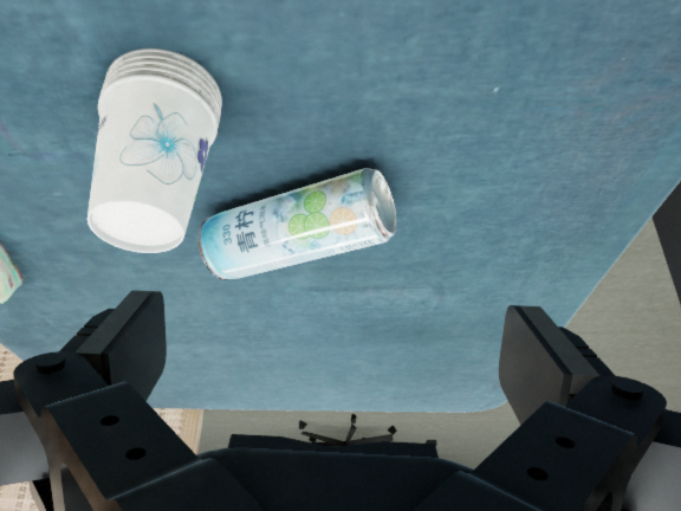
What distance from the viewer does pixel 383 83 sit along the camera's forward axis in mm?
367

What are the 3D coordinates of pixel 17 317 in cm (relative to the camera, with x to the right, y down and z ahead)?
(-37.6, 7.2, 66.7)

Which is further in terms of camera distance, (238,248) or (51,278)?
(51,278)

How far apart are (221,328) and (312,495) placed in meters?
0.632

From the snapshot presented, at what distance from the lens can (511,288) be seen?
0.603 meters

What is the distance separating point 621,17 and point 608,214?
20.0 cm

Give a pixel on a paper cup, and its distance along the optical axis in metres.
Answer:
(127,66), 0.336 metres

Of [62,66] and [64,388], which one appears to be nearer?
[64,388]

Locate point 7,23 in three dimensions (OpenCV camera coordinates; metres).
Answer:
(-0.188, -0.131, 0.324)

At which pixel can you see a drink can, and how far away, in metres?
[325, 218], 0.415 metres

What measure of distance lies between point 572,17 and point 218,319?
1.572 ft

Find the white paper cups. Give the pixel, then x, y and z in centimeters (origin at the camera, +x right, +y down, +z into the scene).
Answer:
[186, 82], at (-9.0, -10.1, 34.0)

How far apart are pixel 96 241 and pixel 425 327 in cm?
36.9

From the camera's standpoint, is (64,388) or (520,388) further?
(520,388)

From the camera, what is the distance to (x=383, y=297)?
2.039 feet

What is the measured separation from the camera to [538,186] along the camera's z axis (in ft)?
1.505

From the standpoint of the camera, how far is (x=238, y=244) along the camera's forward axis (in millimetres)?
443

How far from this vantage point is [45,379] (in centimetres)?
9.8

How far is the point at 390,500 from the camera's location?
0.251 ft

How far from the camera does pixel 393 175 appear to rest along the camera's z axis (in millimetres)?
446
